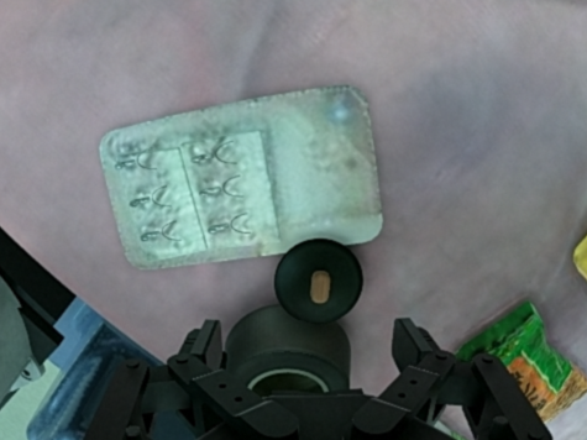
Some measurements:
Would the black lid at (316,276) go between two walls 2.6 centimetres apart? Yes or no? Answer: no
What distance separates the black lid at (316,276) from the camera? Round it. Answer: 24 centimetres
